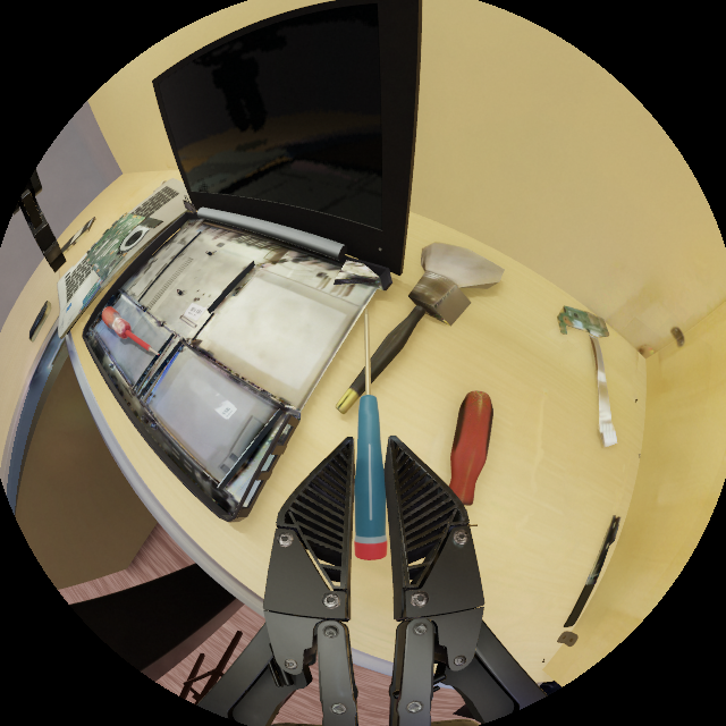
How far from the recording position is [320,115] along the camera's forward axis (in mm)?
130

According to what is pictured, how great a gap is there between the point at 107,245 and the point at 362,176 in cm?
50.8

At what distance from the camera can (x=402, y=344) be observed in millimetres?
203

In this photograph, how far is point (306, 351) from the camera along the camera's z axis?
20.5cm

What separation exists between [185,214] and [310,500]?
0.436 metres

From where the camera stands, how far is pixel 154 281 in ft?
0.826

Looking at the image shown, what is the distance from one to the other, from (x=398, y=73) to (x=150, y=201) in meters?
0.558

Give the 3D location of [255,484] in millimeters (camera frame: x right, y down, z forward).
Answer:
(-76, 86, 161)

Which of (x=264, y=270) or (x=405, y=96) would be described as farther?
(x=264, y=270)

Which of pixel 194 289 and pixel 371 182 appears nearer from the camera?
pixel 371 182

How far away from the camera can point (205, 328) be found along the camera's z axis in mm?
219

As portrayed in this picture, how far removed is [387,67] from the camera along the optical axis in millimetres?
83

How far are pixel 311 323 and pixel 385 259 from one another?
9.0 cm

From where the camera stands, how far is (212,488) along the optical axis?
0.514ft

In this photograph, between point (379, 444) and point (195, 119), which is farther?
point (195, 119)

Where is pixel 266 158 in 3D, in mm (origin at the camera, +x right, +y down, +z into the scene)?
(-92, -194, 183)

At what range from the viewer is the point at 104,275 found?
0.255 meters
